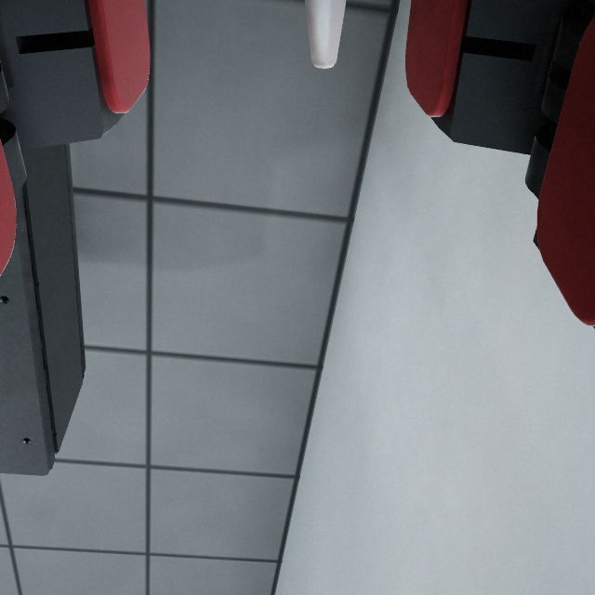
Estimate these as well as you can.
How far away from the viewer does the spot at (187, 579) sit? 1.61 m
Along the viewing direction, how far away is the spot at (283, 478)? 1.39 m
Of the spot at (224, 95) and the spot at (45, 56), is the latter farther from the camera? No
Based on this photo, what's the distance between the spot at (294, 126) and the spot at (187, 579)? 1.18 m
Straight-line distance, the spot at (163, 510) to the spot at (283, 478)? 0.29 m
